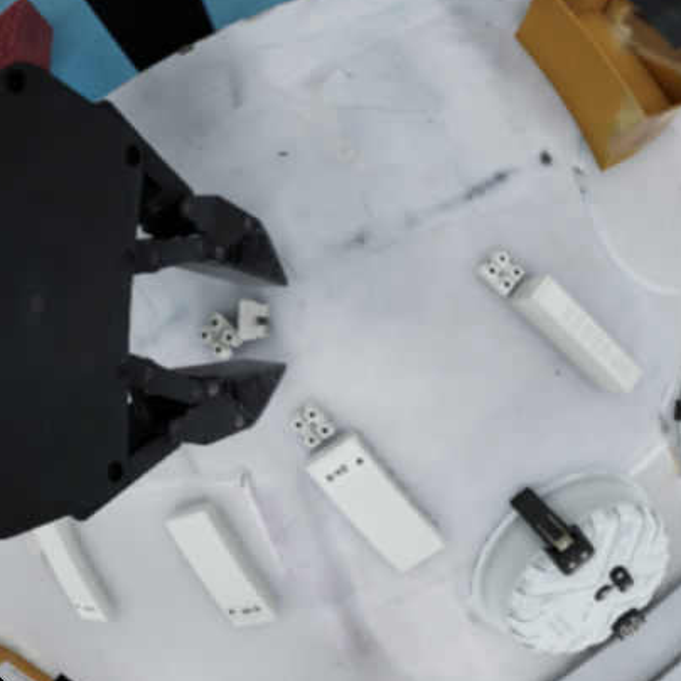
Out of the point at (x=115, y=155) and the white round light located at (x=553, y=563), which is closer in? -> The point at (x=115, y=155) is closer.
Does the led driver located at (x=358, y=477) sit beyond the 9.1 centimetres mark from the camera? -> Yes
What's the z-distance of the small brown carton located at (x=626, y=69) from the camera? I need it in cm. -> About 21.3 centimetres.
